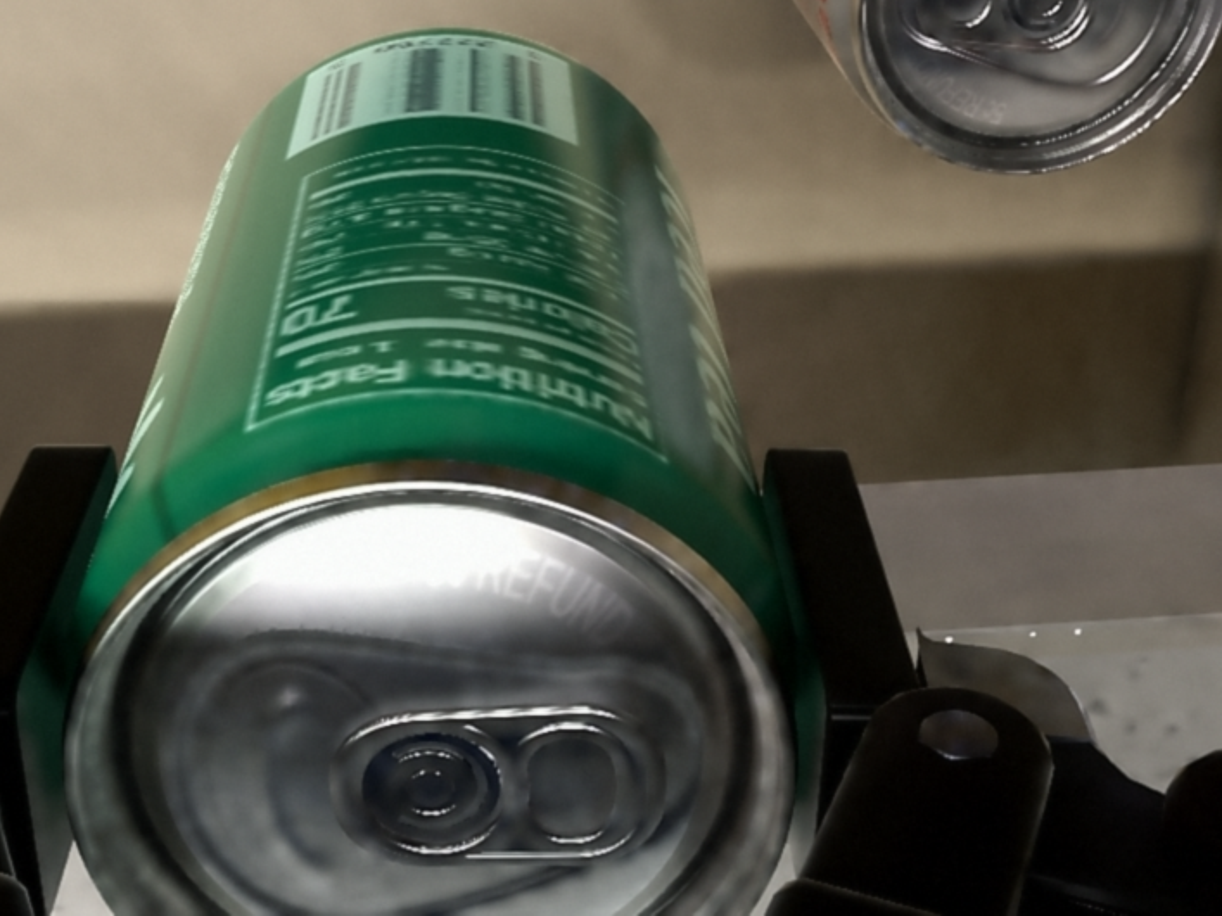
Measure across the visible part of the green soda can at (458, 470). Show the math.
Physical span ≈ 4.9 cm
Edge pixels: (120, 470), (755, 470)
Apparent span = 755 − 120 = 635 px
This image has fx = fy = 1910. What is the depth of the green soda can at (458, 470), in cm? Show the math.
Depth = focal length × physical span ÷ apparent span = 1910 × 4.9 ÷ 635 = 14.7 cm
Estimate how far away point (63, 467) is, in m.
0.160
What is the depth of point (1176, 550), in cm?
25.9
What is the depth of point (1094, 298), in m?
0.410
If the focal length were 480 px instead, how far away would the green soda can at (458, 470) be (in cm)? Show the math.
Depth = focal length × physical span ÷ apparent span = 480 × 4.9 ÷ 635 = 3.7 cm
